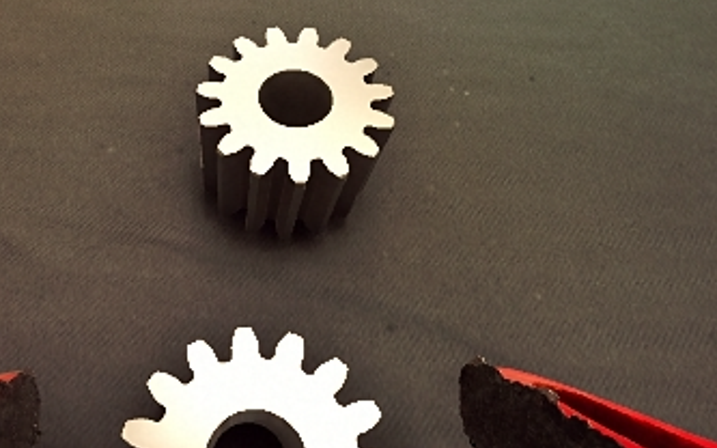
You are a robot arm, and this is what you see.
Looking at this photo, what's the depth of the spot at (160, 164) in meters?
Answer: 0.112 m
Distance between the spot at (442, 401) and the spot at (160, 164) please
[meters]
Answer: 0.086 m
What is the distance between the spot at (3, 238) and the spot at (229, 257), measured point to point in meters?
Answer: 0.055 m
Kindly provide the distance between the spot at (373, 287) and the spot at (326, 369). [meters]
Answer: 0.039 m
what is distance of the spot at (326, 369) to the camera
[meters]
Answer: 0.075 m
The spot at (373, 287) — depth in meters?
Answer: 0.112 m
